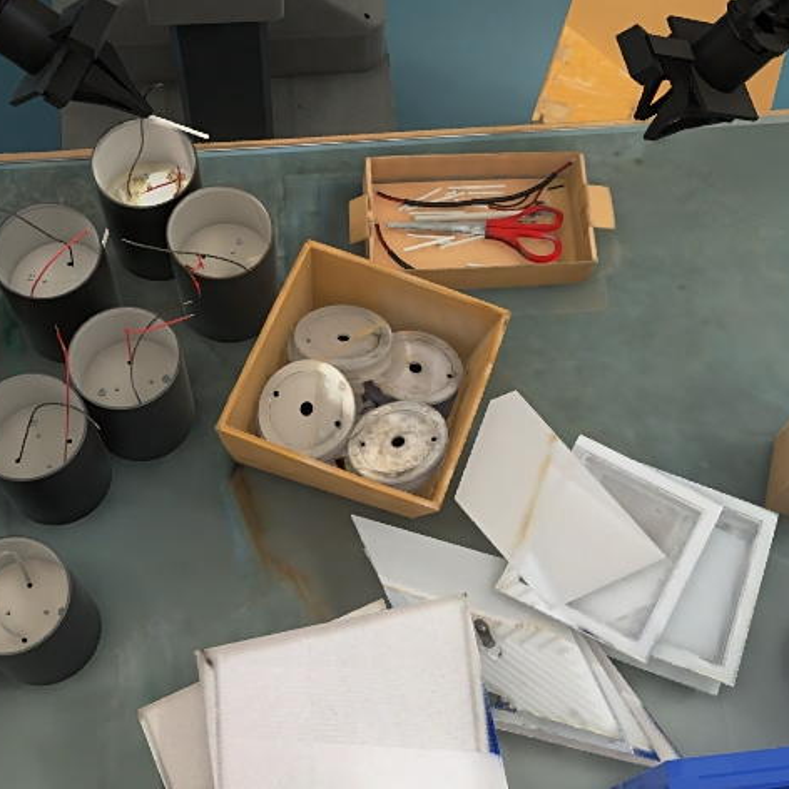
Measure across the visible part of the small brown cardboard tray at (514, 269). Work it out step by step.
Actual size ≈ 26.5 cm
Edges: (349, 224), (613, 217)
Apparent size = √((613 − 349)² + (224 − 217)²) = 264 px
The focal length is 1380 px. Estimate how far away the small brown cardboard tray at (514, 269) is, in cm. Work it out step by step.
Distance = focal length × actual size ÷ apparent size = 1380 × 26.5 ÷ 264 = 138.5 cm
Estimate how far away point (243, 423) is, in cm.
124.8
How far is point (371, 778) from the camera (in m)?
1.01
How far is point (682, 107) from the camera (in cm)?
121.7
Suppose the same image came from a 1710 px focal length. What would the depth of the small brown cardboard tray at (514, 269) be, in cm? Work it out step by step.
Distance = focal length × actual size ÷ apparent size = 1710 × 26.5 ÷ 264 = 171.6 cm
